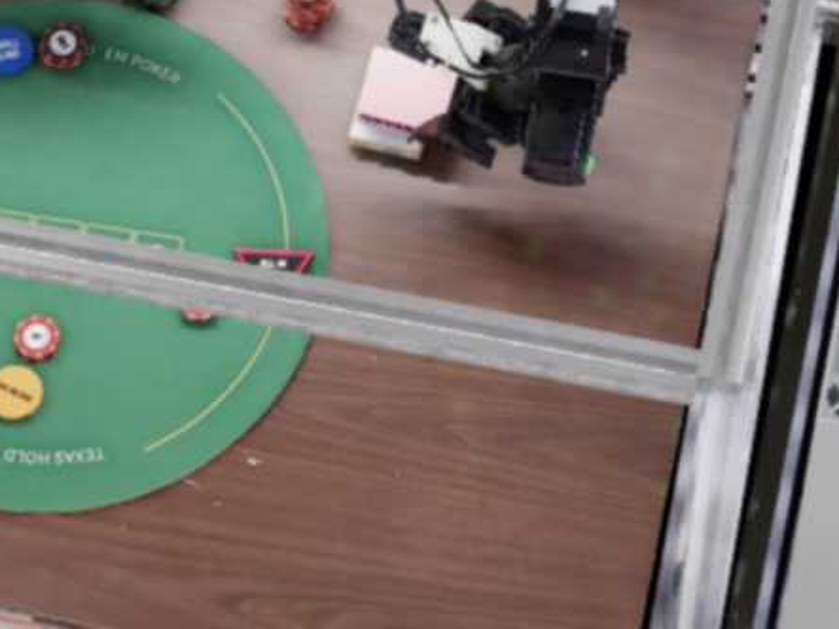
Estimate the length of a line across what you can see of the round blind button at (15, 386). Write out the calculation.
True span ≈ 4.9 cm
Opposite edges: (15, 366), (15, 420)
Span in the image = 420 − 366 = 54 px
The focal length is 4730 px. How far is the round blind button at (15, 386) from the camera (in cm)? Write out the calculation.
Depth = focal length × true span / span in the image = 4730 × 4.9 / 54 = 429.2 cm
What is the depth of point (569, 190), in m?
4.216
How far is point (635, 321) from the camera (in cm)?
416.9
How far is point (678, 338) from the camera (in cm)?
416.3
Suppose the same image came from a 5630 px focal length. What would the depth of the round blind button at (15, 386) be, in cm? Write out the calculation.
Depth = focal length × true span / span in the image = 5630 × 4.9 / 54 = 510.9 cm
